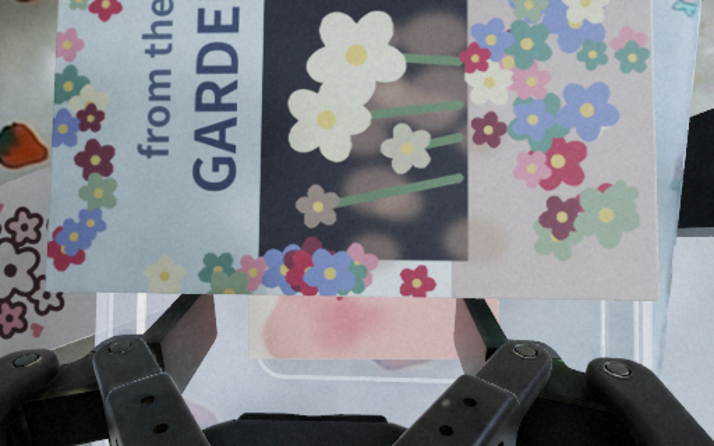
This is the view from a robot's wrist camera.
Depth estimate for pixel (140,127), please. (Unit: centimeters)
Close to 12.4 cm.

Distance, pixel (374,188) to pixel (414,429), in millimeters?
Best guess: 64 mm.

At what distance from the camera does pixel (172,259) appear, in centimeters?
It's about 12.2 cm away.

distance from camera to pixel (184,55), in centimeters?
Roughly 12.4 cm.

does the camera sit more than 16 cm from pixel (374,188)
nope

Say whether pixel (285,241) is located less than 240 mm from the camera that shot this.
yep

